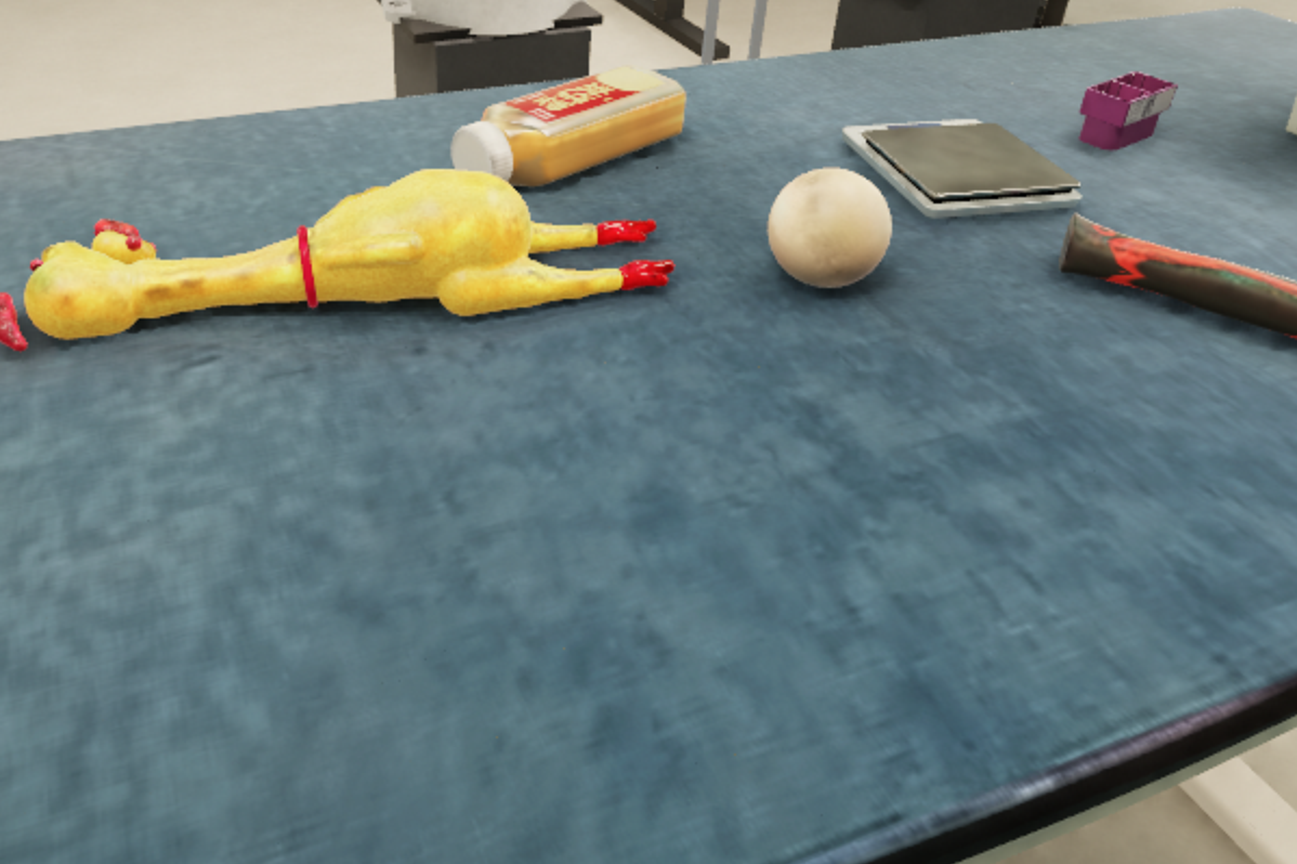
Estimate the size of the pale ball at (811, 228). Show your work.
Actual size ≈ 6.2 cm
Edges: (768, 228), (892, 228)
Apparent size = 892 - 768 = 124 px
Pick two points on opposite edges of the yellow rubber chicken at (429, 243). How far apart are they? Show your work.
Actual size ≈ 32.2 cm
Edges: (30, 267), (653, 230)
Apparent size = √((653 - 30)² + (267 - 230)²) = 624 px
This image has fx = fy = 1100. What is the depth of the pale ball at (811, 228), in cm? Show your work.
Depth = focal length × actual size / apparent size = 1100 × 6.2 / 124 = 55.0 cm
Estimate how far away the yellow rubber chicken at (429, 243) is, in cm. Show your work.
Depth = focal length × actual size / apparent size = 1100 × 32.2 / 624 = 56.8 cm
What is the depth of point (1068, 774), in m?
0.343
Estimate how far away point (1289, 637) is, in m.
0.391
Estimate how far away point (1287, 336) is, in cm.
55.9
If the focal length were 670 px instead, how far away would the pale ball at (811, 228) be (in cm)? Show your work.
Depth = focal length × actual size / apparent size = 670 × 6.2 / 124 = 33.5 cm
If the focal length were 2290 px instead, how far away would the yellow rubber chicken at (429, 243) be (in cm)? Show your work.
Depth = focal length × actual size / apparent size = 2290 × 32.2 / 624 = 118.2 cm
